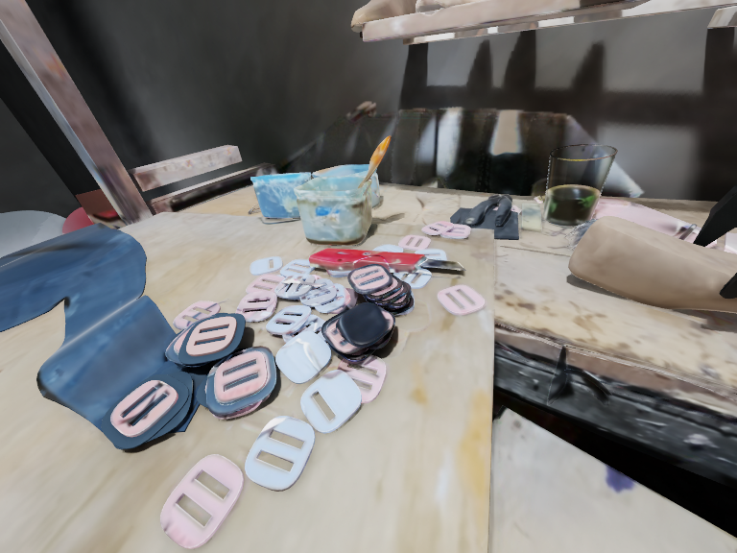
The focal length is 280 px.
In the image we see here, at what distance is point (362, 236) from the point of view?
41.8 centimetres

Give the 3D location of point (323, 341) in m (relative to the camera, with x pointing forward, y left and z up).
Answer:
(0.257, 0.041, -0.060)

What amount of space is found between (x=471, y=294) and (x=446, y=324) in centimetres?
5.2

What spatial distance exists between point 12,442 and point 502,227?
58.0 centimetres

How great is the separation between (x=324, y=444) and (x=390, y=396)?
59mm

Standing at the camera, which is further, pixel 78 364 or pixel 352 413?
pixel 78 364

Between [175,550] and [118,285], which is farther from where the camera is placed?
[118,285]

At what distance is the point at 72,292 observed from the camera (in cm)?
37.0

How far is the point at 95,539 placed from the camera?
0.547ft

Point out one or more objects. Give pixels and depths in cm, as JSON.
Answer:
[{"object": "blue sheet", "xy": [83, 371], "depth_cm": 23.5}, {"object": "tub", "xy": [343, 208], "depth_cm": 38.2}, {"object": "pink buckle blank", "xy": [170, 517], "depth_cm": 16.9}]

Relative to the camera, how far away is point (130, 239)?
50.1 cm

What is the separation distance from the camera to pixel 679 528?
20.0cm

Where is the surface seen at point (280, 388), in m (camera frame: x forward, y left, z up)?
(0.234, 0.074, -0.094)

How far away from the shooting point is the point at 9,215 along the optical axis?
2.869ft

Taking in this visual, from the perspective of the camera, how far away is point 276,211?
522mm

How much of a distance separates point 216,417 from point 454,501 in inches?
6.92

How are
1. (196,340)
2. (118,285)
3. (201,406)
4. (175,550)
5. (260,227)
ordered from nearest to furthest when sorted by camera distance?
(175,550), (201,406), (196,340), (118,285), (260,227)

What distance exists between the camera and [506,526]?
211 millimetres
